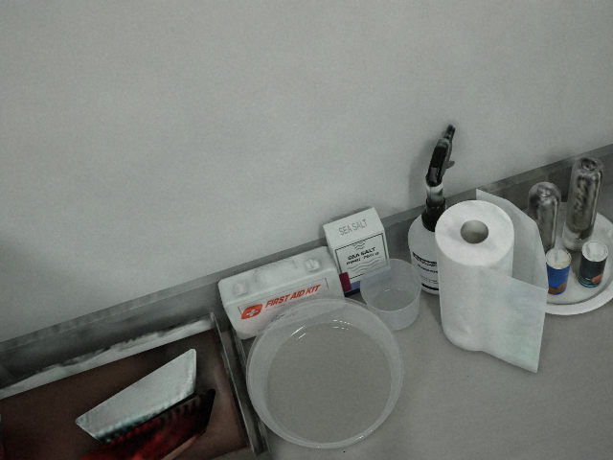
Prompt: Can you estimate how far the white slab at [163, 391] is from the frosted plastic cup at [398, 300]? Measure in m. No need to be exact. Leave out the unit.
Response: 0.4

Prompt: Of the two, the clear plastic tub at [305, 360] and the paper towel roll at [484, 263], which one is farther back?
Response: clear plastic tub

Prompt: Could you estimate how much farther the frosted plastic cup at [398, 300] is from the camera than point [43, 70]? Measure in m. No need to be exact. Leave out the unit.
Response: 0.5

Prompt: For this image, is the camera closer to the white slab at [163, 391] or not, when compared with point [234, 113]?
Response: no

Prompt: Estimate how far from the lens the steel grinder at [582, 216] is. Measure in m. No need to be exact. Leave out the unit.
Response: 1.4

Prompt: Does point [513, 172] sit beyond the 4m mark from the camera?
Response: no

Prompt: What's the extra depth of point [285, 240] beyond point [178, 119]? Measure in m. No need to be exact. Leave out the unit.
Response: 0.3

Prompt: What depth would a depth sensor at the camera report for point [117, 265]? Measure in m. No need to be exact. Leave out the unit.
Response: 1.4

